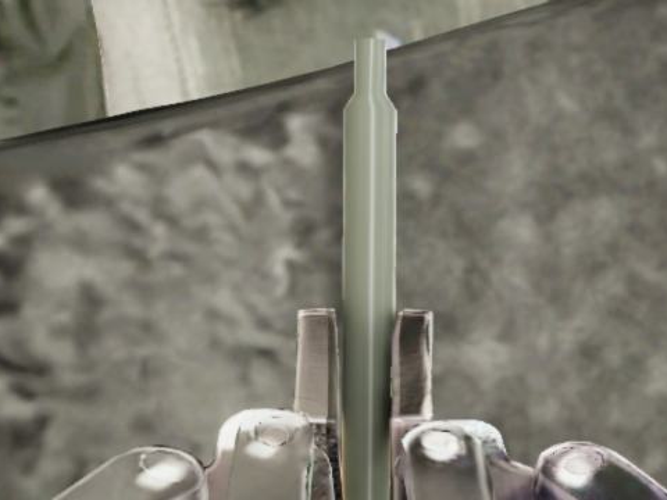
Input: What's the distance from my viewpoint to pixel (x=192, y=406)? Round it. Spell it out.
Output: twenty-five centimetres
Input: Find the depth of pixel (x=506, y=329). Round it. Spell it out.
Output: twenty-five centimetres
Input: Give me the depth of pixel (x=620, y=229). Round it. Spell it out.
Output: twenty-five centimetres
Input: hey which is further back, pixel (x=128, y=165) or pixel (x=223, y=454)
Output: pixel (x=128, y=165)
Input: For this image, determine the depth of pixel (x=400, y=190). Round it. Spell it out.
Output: twenty-five centimetres
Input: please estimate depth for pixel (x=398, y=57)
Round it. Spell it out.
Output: twenty-five centimetres
